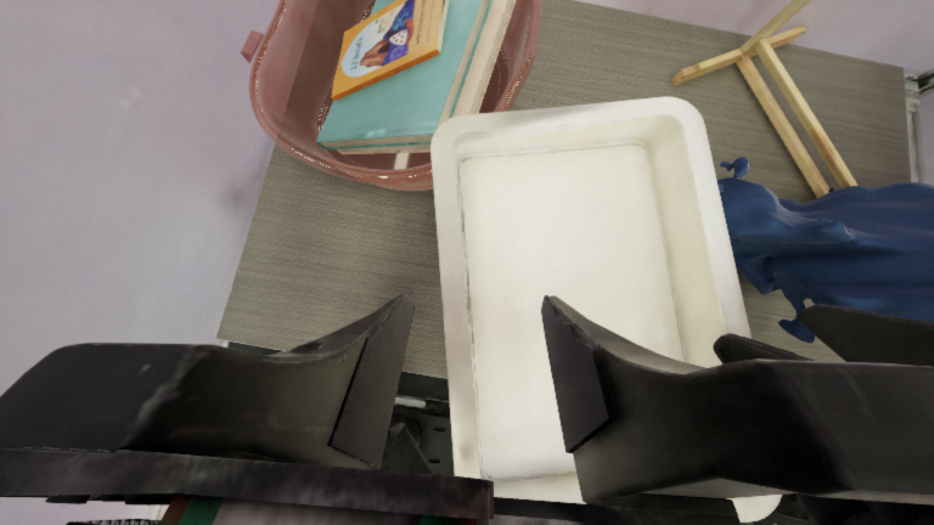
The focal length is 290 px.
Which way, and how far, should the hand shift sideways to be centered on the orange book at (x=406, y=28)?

Relative to the jaws, the side-to-side position of the orange book at (x=406, y=28) is 116 mm to the left.

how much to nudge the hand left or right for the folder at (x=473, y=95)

Laterally, the folder at (x=473, y=95) lies away from the gripper tips by 17 mm to the left.

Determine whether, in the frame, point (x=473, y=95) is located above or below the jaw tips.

In the frame, point (x=473, y=95) is above the jaw tips.

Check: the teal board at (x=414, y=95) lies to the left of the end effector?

yep

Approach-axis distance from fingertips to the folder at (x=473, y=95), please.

To be level with the folder at (x=473, y=95), the gripper must still advance 294 mm.

